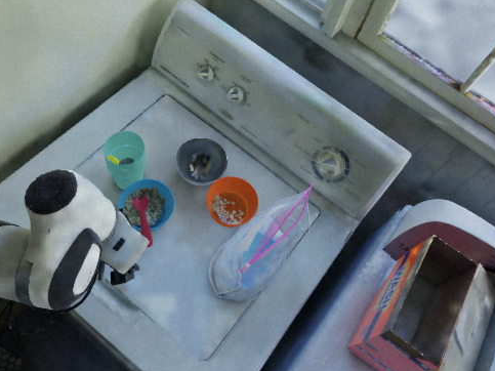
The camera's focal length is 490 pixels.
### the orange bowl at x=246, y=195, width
11.6 cm

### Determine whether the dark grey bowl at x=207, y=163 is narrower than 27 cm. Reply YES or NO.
YES

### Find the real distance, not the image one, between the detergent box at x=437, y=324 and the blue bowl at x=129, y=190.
69.8 cm

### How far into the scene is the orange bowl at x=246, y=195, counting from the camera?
115.5 cm

